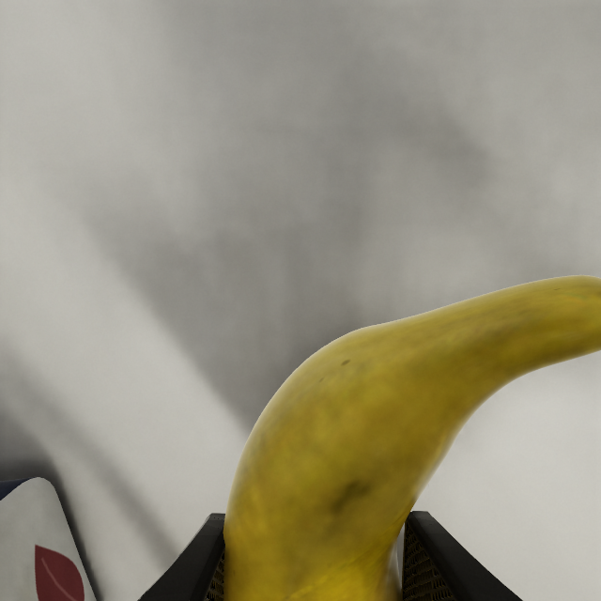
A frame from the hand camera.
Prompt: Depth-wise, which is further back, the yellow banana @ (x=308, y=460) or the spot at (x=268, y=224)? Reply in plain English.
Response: The spot at (x=268, y=224), it's more distant.

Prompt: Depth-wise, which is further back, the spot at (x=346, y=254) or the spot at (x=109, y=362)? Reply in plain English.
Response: The spot at (x=109, y=362), it's more distant.

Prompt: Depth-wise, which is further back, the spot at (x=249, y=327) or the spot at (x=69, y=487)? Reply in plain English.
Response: The spot at (x=69, y=487), it's more distant.

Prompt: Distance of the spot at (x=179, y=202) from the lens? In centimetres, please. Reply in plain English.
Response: Close to 13.2 centimeters.

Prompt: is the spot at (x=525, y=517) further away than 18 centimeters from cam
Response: No

